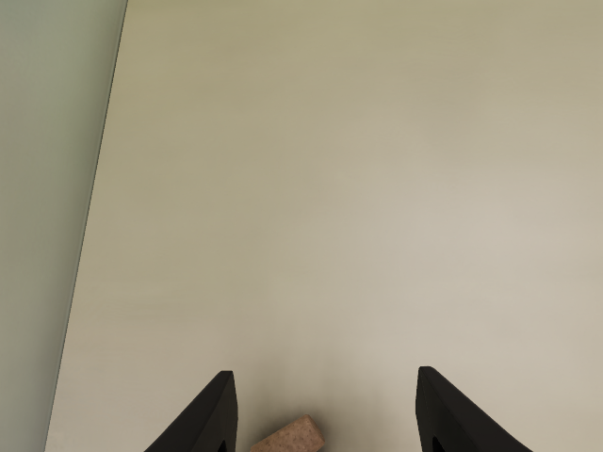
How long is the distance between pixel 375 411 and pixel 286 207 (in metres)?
0.121

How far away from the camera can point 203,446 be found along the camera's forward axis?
0.078m

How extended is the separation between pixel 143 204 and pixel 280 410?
0.489 ft

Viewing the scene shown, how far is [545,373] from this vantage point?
0.730 ft

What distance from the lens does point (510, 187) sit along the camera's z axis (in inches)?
9.64

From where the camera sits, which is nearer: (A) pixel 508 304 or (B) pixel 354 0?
(A) pixel 508 304

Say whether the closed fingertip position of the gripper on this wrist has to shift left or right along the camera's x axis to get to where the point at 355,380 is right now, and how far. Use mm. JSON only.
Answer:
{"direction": "right", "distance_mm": 23}

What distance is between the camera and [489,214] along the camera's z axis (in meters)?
0.244

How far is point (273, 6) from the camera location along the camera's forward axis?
299 mm

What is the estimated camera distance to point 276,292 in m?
0.257

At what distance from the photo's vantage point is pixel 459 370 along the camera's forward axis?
230mm

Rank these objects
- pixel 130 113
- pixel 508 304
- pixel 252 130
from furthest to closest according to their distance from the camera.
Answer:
pixel 130 113
pixel 252 130
pixel 508 304

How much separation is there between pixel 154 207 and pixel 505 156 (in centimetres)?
21.0

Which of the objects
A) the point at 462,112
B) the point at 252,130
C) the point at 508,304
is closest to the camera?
the point at 508,304

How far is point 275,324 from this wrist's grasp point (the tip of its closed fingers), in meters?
0.148

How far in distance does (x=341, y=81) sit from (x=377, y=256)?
11.1 centimetres

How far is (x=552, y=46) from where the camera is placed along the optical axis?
0.257m

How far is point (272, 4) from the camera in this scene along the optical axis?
0.299 meters

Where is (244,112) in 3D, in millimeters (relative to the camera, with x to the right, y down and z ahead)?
(-36, -72, 286)

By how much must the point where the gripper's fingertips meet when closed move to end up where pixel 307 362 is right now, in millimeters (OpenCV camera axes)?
(-2, 35, 138)

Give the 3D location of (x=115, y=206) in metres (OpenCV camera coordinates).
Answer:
(-0.119, -0.012, 0.289)

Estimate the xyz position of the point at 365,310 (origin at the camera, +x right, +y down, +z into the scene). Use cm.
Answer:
(3.5, 4.6, 24.5)

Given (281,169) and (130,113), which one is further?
(130,113)

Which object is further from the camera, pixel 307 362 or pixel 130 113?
pixel 130 113

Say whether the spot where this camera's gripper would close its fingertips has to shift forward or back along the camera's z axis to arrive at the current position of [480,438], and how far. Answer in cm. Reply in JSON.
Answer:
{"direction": "back", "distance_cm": 3.5}

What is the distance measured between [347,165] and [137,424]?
0.191 metres

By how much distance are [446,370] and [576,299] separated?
7.4 centimetres
